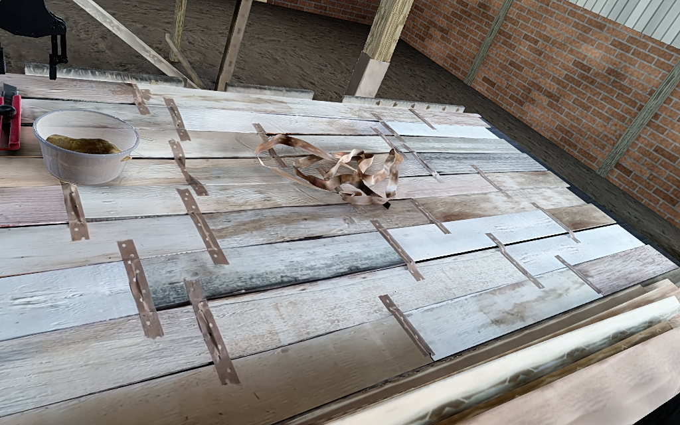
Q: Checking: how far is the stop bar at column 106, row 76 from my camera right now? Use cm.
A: 81.4cm
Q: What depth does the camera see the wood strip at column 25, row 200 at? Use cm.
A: 53.8cm
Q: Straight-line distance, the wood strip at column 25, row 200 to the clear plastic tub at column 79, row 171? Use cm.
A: 6.6cm
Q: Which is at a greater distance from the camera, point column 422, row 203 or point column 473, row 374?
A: point column 422, row 203
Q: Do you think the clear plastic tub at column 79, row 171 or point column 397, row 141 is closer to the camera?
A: the clear plastic tub at column 79, row 171
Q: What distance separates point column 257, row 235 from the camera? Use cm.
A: 61.8cm
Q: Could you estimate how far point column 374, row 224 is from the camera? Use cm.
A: 73.5cm
